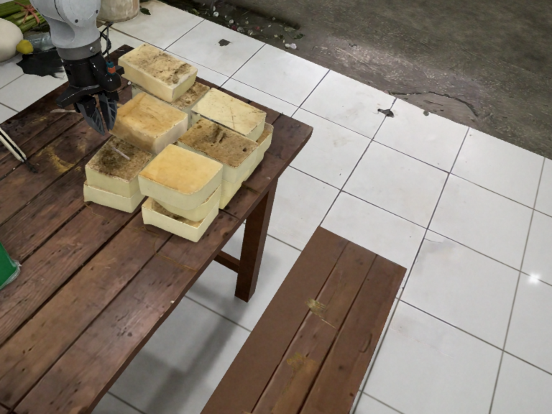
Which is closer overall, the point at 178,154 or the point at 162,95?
the point at 178,154

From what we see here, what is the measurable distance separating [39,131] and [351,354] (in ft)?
2.992

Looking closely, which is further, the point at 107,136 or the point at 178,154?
the point at 107,136

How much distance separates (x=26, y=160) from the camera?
112.5 cm

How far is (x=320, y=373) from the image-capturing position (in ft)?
4.034

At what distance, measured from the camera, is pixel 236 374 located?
119.9 cm

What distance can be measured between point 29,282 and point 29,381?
191mm

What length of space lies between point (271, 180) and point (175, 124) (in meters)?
0.263

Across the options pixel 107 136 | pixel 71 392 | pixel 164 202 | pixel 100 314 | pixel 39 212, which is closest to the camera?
pixel 71 392

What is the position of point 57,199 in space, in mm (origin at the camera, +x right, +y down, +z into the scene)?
(-454, -16, 1076)

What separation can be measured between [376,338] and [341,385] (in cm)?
16.4

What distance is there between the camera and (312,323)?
4.313 ft

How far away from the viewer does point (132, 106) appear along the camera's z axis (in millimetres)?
1082

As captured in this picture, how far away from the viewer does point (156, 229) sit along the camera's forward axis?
106.1cm

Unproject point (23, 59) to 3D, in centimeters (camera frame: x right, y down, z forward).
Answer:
(-124.2, -72.6, 254.3)

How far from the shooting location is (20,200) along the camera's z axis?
1.060 m

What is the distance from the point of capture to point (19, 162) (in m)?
1.127
